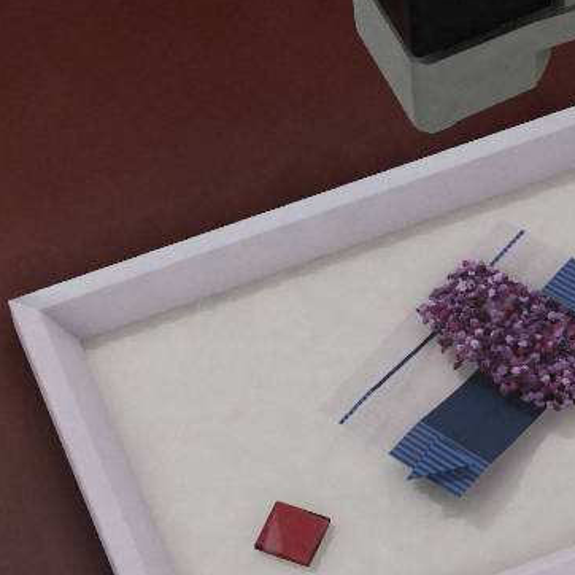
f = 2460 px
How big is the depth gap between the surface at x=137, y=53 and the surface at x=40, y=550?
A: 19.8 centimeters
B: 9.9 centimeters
B
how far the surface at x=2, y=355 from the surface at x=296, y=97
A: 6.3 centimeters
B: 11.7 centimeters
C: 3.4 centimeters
B
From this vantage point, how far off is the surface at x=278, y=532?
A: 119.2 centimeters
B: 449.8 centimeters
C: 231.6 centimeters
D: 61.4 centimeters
D
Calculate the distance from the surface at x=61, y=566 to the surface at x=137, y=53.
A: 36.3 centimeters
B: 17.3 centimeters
B
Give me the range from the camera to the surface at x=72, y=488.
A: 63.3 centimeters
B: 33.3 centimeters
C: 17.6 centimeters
A
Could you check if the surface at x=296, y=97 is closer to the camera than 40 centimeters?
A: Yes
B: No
B
